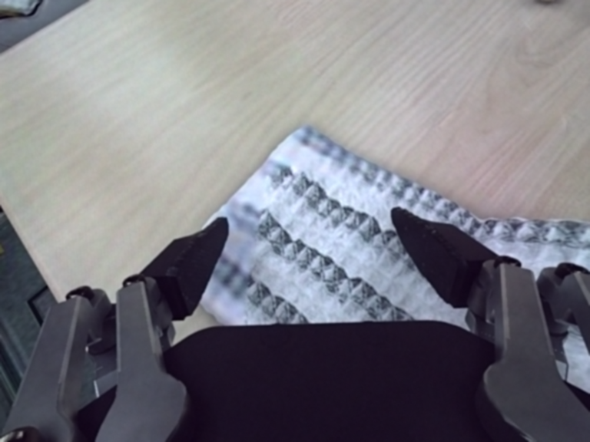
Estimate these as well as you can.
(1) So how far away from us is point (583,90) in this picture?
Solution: 6.5 inches
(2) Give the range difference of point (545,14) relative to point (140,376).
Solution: 6.1 inches
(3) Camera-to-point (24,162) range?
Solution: 6.8 inches
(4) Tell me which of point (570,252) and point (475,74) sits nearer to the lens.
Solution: point (570,252)
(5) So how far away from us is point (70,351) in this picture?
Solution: 1.6 inches
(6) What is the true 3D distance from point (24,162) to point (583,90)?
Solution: 16.7 inches
